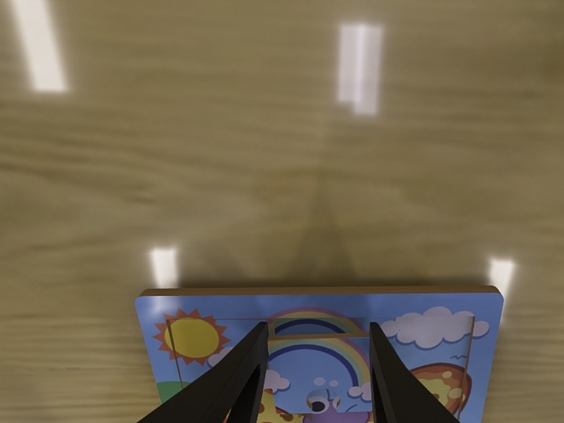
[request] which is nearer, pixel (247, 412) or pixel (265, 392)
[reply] pixel (247, 412)
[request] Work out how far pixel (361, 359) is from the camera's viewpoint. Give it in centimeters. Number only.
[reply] 14.1
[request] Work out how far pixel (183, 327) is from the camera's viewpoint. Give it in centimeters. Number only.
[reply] 15.7
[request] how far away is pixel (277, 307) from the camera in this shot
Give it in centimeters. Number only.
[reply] 14.5
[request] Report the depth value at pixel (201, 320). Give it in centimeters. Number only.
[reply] 15.4
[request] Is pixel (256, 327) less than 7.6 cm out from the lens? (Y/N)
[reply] N
